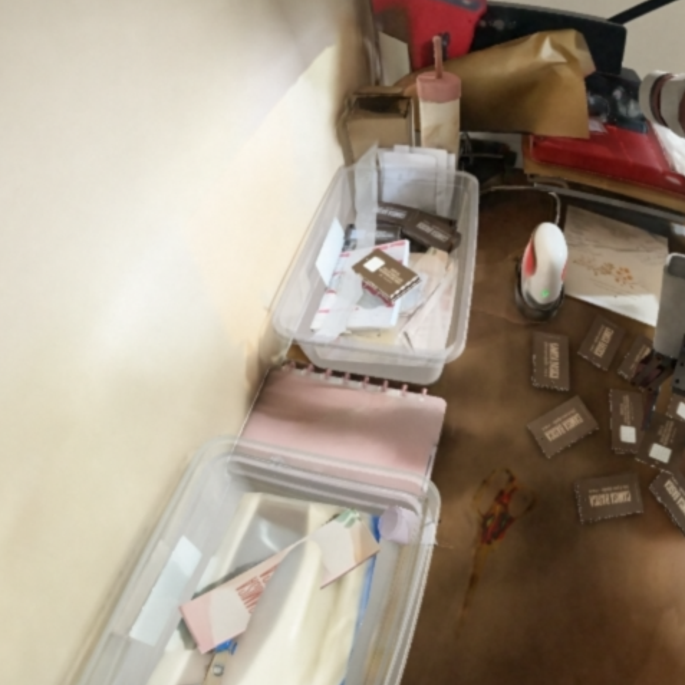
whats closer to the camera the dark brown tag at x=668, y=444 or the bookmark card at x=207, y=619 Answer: the bookmark card
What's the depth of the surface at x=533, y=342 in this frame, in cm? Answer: 58.3 cm
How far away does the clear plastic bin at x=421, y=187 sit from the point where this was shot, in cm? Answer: 68.7 cm
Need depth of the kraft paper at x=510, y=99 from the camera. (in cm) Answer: 64.9 cm
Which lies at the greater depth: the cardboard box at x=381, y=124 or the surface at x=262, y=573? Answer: the cardboard box at x=381, y=124
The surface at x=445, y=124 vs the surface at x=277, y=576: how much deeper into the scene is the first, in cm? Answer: 28.8 cm
